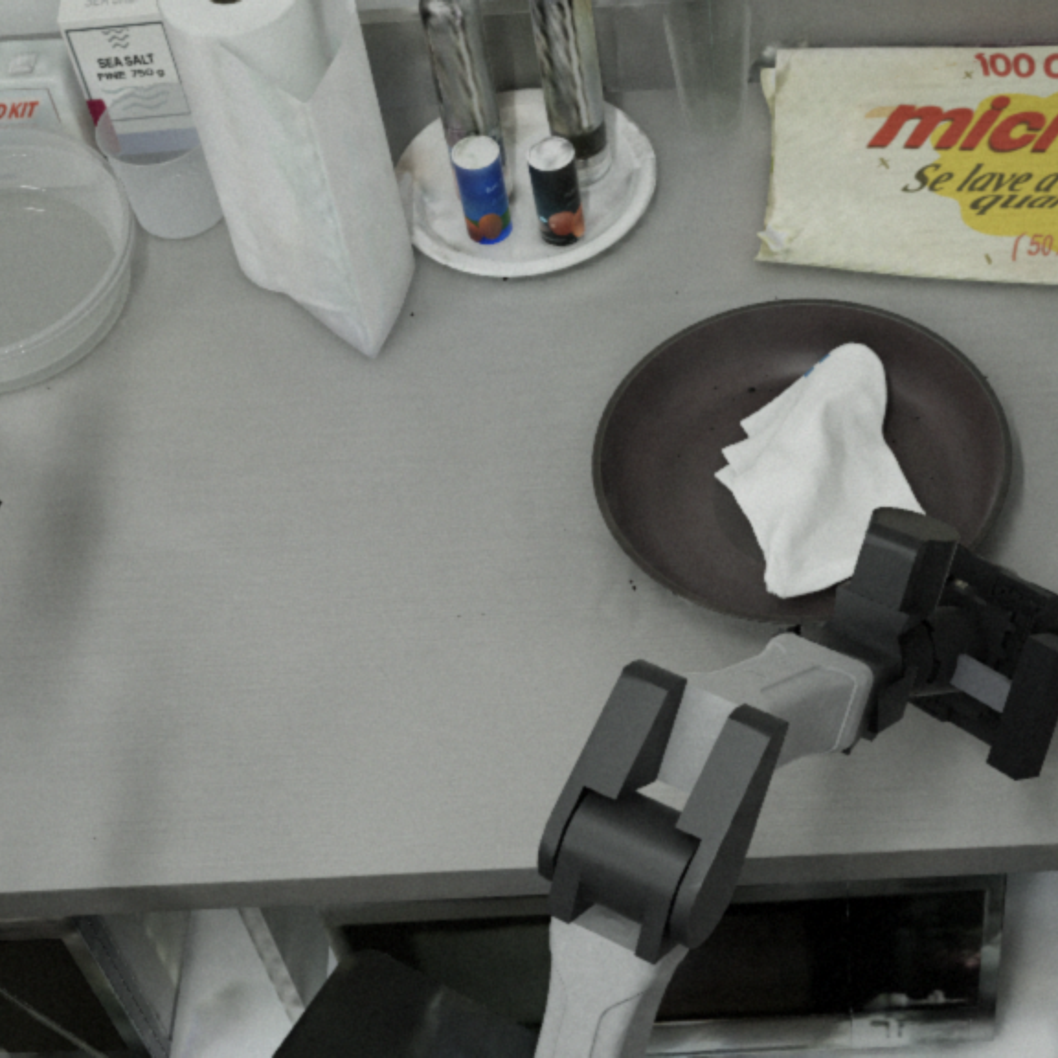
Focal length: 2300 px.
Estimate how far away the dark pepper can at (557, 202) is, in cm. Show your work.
Physical span ≈ 9.6 cm
Endpoints: (548, 138), (564, 246)
Span in the image = √((564 − 548)² + (246 − 138)²) = 109 px
Depth = focal length × physical span / span in the image = 2300 × 9.6 / 109 = 202.6 cm
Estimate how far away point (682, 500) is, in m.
1.768
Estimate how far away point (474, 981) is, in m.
1.818
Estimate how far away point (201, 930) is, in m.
2.056
